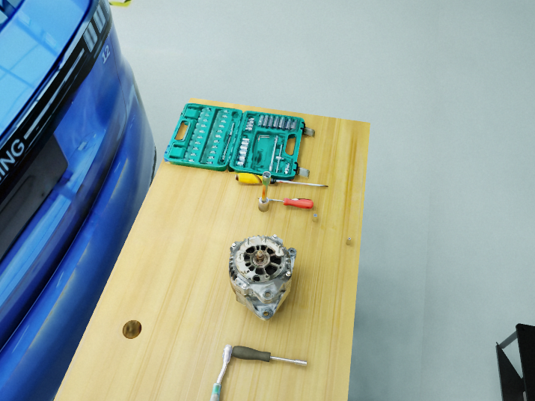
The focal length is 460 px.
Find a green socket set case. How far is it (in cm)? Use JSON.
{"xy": [197, 139], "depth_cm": 139.6}
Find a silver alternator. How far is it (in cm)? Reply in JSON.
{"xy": [258, 263], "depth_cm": 100.8}
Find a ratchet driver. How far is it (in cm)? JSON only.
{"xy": [251, 354], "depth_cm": 99.2}
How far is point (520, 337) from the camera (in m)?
1.533
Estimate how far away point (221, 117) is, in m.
1.455
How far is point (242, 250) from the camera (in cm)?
102.5
